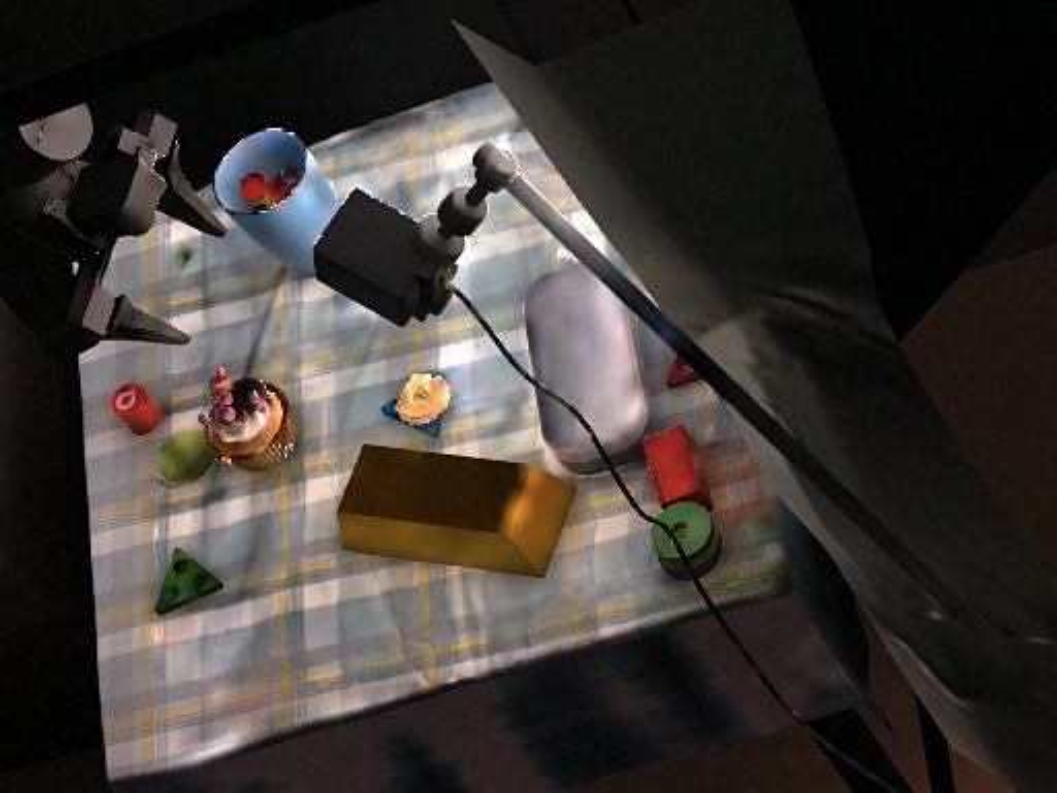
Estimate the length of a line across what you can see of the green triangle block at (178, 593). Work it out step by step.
Physical size ≈ 4.5 cm
Endpoints: (161, 615), (200, 565)
Apparent size = √((200 - 161)² + (615 - 565)²) = 63 px
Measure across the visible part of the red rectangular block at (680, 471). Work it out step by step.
Physical size ≈ 3.5 cm
Endpoints: (652, 478), (701, 466)
Apparent size = √((701 - 652)² + (478 - 466)²) = 50 px
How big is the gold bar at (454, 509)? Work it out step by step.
Physical size ≈ 16.0 cm
Endpoints: (343, 494), (563, 525)
Apparent size = √((563 - 343)² + (525 - 494)²) = 222 px
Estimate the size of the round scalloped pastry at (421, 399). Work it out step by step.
Physical size ≈ 3.9 cm
Endpoints: (396, 399), (447, 399)
Apparent size = 447 - 396 = 51 px
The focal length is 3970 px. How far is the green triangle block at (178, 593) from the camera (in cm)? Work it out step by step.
Distance = focal length × physical size / apparent size = 3970 × 4.5 / 63 = 283.6 cm
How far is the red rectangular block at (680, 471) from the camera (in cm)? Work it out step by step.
Distance = focal length × physical size / apparent size = 3970 × 3.5 / 50 = 277.9 cm
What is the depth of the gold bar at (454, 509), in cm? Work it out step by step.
Distance = focal length × physical size / apparent size = 3970 × 16.0 / 222 = 286.1 cm
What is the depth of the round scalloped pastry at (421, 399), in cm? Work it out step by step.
Distance = focal length × physical size / apparent size = 3970 × 3.9 / 51 = 303.6 cm
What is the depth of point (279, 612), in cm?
283.5
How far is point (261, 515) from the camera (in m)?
2.887
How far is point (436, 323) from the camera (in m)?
2.917
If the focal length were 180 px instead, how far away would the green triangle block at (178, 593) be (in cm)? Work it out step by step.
Distance = focal length × physical size / apparent size = 180 × 4.5 / 63 = 12.9 cm
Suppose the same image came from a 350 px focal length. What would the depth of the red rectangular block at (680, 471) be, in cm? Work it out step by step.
Distance = focal length × physical size / apparent size = 350 × 3.5 / 50 = 24.5 cm
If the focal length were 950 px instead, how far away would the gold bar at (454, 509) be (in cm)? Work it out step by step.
Distance = focal length × physical size / apparent size = 950 × 16.0 / 222 = 68.5 cm
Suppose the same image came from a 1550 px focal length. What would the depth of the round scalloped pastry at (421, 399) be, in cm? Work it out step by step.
Distance = focal length × physical size / apparent size = 1550 × 3.9 / 51 = 118.5 cm
